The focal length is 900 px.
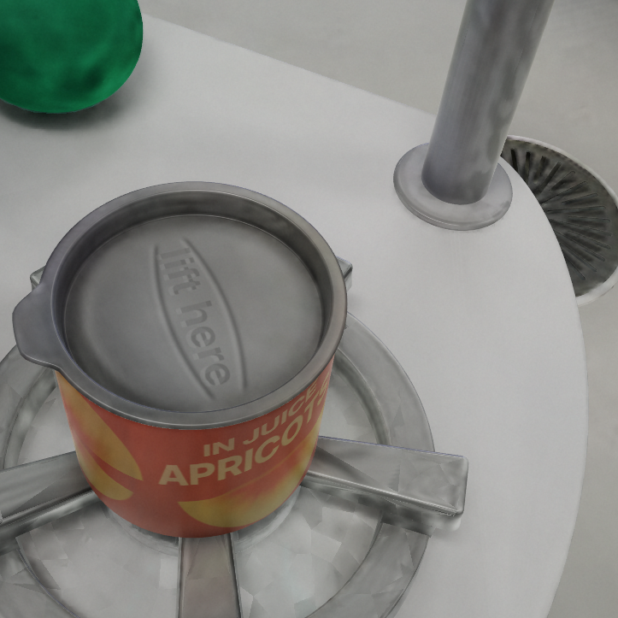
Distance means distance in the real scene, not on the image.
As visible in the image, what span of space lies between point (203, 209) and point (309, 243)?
0.093 ft

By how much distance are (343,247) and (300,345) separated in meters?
0.120

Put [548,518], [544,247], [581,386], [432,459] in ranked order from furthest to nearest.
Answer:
1. [544,247]
2. [581,386]
3. [548,518]
4. [432,459]

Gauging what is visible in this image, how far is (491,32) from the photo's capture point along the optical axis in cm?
26.4

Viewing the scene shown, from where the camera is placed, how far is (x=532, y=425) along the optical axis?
275 millimetres

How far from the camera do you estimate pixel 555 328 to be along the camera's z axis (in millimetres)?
297

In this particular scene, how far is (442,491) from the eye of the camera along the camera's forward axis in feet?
0.757

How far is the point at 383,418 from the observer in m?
0.259

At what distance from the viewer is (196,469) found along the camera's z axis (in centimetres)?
18.9

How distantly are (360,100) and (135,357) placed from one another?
0.654 ft

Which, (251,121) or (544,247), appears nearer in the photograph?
(544,247)

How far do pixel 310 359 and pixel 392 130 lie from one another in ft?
0.604

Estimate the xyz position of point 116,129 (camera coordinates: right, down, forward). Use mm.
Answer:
(-72, -67, 335)

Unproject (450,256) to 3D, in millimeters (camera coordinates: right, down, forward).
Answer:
(49, -18, 312)

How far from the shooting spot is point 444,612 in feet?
0.784

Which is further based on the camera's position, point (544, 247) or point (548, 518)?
point (544, 247)

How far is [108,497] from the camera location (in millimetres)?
216
